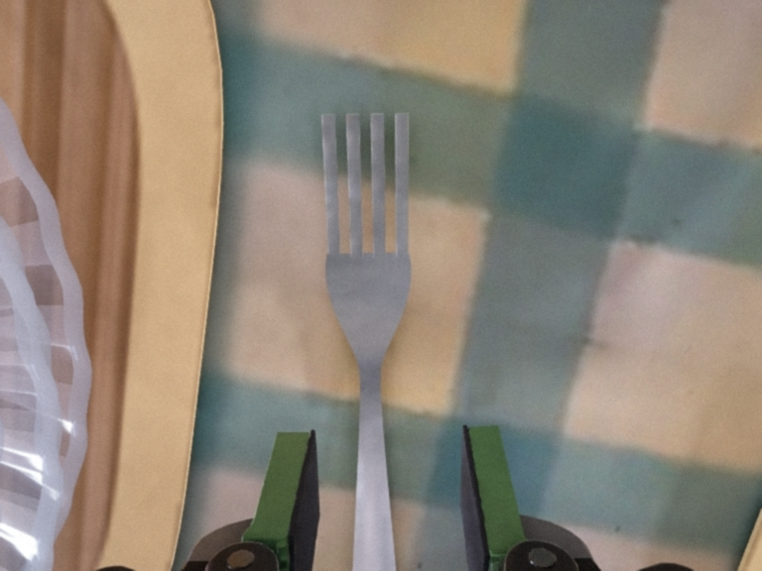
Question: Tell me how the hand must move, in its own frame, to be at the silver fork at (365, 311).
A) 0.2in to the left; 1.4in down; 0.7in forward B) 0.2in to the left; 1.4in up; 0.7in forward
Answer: B) 0.2in to the left; 1.4in up; 0.7in forward

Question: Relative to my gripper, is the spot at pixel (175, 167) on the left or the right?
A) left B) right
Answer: A) left

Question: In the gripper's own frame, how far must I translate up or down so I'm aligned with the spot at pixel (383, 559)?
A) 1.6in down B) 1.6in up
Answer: A) 1.6in down

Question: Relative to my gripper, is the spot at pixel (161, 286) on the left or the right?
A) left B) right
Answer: A) left

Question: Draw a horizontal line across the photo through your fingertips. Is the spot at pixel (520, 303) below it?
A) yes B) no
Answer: B) no

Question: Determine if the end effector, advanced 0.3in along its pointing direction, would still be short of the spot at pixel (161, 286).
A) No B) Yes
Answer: B) Yes

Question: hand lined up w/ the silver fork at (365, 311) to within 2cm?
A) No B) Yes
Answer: A) No

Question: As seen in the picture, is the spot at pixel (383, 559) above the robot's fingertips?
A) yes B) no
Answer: B) no

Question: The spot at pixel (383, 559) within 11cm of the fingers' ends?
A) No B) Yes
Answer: B) Yes

